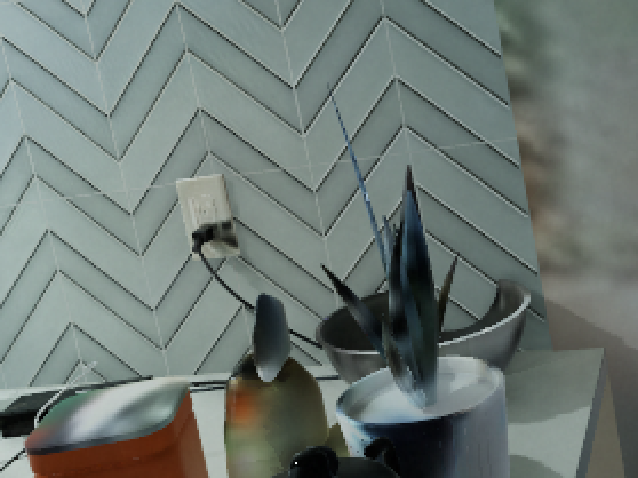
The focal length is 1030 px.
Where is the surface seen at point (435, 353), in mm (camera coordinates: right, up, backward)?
(102, -100, -898)

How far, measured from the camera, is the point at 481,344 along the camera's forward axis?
1.212m

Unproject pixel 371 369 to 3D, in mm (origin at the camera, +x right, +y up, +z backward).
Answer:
(65, -154, -1233)

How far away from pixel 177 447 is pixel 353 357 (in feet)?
1.127

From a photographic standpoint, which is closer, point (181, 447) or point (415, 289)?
point (415, 289)

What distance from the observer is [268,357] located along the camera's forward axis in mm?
1015

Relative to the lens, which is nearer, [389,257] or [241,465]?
[389,257]

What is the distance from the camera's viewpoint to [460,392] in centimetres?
91.5

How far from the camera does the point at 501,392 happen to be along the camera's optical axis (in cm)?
87.2

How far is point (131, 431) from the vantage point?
91.6 centimetres

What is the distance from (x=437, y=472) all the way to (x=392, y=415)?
72 millimetres

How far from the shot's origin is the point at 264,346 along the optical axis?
1.010 meters

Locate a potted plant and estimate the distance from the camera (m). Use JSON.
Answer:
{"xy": [447, 405], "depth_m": 0.892}

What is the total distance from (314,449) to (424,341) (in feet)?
0.682

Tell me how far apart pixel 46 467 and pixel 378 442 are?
0.301m

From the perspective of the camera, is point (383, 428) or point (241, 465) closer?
point (383, 428)

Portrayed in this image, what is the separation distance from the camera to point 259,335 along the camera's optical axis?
1.007 m

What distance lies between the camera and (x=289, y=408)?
103.5 centimetres
